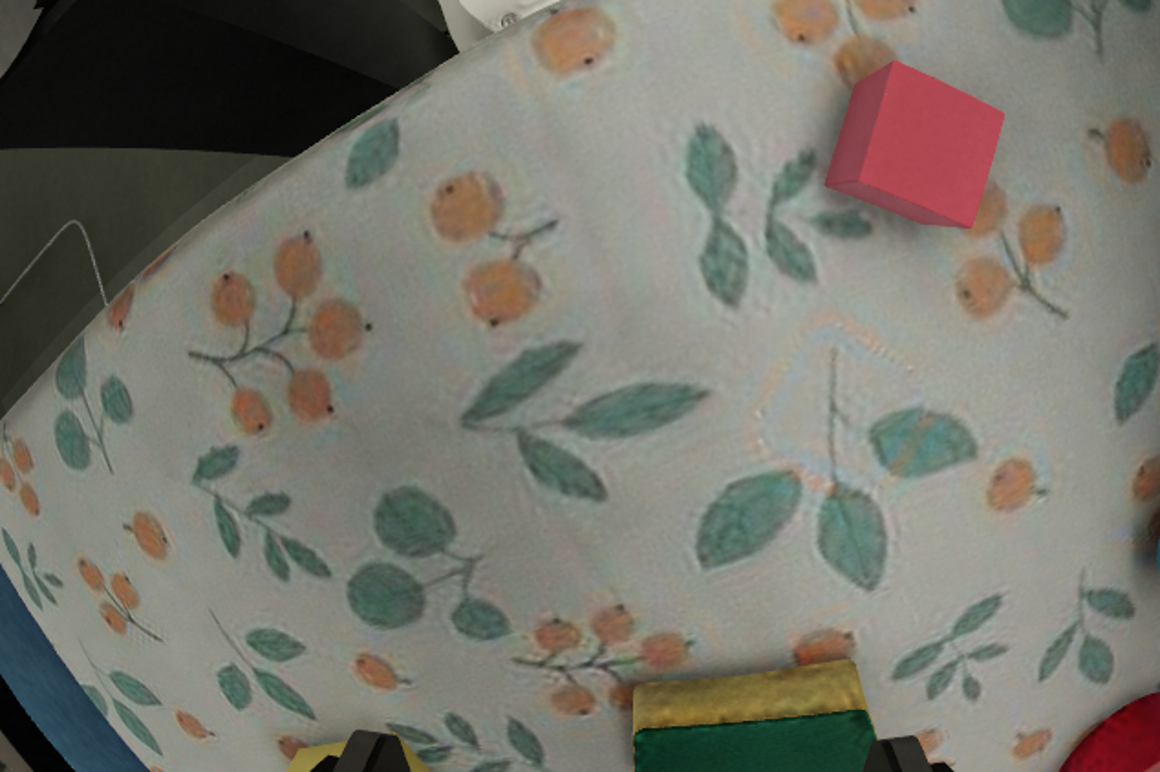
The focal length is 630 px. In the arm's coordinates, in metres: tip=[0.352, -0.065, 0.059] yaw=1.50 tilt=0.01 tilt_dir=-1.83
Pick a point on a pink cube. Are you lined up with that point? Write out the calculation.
Pink cube: at (890, 130)
Spot straight below the gripper: (645, 490)
Gap right in the picture ≈ 0.062 m
Gap up in the picture ≈ 0.113 m
Picture right, in the arm's axes = (cos(yaw), sin(yaw)) = (cos(1.50), sin(1.50)) = (0.071, 0.997)
Picture up, in the arm's axes = (-sin(yaw), cos(yaw)) = (-0.997, 0.071)
Move = gap right × picture right + gap up × picture up = 0.062 × (0.071, 0.997) + 0.113 × (-0.997, 0.071) = (-0.108, 0.070) m
Target = tip + move = (0.352, -0.065) + (-0.108, 0.070) = (0.244, 0.005) m
Distance to move = √((-0.108)² + 0.070²) = 0.129 m
Lined up (within 0.02 m)? 0.129 ≥ 0.02, so no
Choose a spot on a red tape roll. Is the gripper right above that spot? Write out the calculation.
Red tape roll: at (1126, 734)
Spot straight below the gripper: (645, 490)
Gap right in the picture ≈ 0.249 m
Gap up in the picture ≈ -0.143 m
Picture right, in the arm's axes = (cos(yaw), sin(yaw)) = (cos(1.50), sin(1.50)) = (0.071, 0.997)
Picture up, in the arm's axes = (-sin(yaw), cos(yaw)) = (-0.997, 0.071)
Move = gap right × picture right + gap up × picture up = 0.249 × (0.071, 0.997) + (-0.143) × (-0.997, 0.071) = (0.160, 0.238) m
Target = tip + move = (0.352, -0.065) + (0.160, 0.238) = (0.512, 0.173) m
Distance to move = √(0.160² + 0.238²) = 0.287 m
Lined up (within 0.02 m)? 0.287 ≥ 0.02, so no
